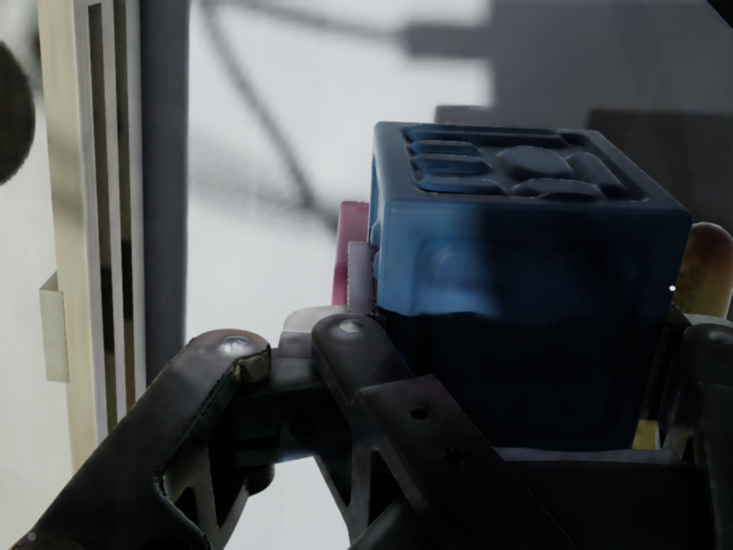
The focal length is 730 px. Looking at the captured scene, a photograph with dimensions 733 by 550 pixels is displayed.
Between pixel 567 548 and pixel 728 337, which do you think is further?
pixel 728 337

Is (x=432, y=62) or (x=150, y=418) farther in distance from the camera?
(x=432, y=62)

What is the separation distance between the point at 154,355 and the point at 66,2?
0.455ft

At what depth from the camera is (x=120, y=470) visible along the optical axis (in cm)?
8.9

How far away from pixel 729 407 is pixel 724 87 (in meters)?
0.16

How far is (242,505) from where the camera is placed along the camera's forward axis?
0.12 metres

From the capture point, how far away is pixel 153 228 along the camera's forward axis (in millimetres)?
248

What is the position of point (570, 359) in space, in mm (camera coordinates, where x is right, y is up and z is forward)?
(38, -16, 137)

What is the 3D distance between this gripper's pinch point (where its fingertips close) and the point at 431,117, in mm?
80

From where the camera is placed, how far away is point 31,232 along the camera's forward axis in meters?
0.24

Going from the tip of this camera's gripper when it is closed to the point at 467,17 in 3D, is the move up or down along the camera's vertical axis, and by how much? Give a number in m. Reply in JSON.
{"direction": "up", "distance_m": 0.079}

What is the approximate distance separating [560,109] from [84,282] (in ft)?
0.50

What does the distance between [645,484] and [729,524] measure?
0.55 inches

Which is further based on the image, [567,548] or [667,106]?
[667,106]

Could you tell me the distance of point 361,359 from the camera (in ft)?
0.38

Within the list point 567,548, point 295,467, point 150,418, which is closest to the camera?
point 567,548

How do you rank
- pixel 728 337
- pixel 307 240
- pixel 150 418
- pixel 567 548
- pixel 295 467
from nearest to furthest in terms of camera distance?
pixel 567 548 → pixel 150 418 → pixel 728 337 → pixel 307 240 → pixel 295 467

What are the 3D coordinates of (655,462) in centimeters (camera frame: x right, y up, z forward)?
(4.0, -2.6, 10.0)

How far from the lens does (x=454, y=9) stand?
0.718 ft

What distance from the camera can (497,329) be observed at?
0.437ft

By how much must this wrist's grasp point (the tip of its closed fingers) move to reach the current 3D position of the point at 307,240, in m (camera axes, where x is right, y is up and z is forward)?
(-0.048, 0.013, 0.079)

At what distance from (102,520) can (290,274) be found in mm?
176

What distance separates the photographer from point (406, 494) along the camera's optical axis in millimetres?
88

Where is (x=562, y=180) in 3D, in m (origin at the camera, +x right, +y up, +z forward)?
(0.037, 0.018, 0.136)

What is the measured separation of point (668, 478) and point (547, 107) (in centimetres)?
15.9

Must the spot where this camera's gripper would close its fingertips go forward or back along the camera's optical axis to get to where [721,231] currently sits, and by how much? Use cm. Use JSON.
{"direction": "forward", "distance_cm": 5.8}

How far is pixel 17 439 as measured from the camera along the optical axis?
0.914ft
